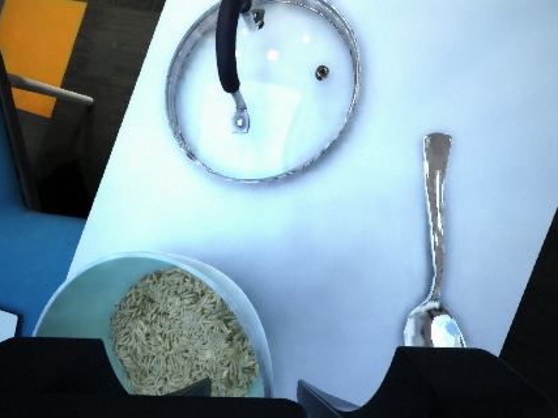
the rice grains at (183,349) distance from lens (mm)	156
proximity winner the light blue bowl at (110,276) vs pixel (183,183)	light blue bowl at (110,276)
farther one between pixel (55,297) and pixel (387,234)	pixel (387,234)
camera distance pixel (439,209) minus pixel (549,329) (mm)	-520
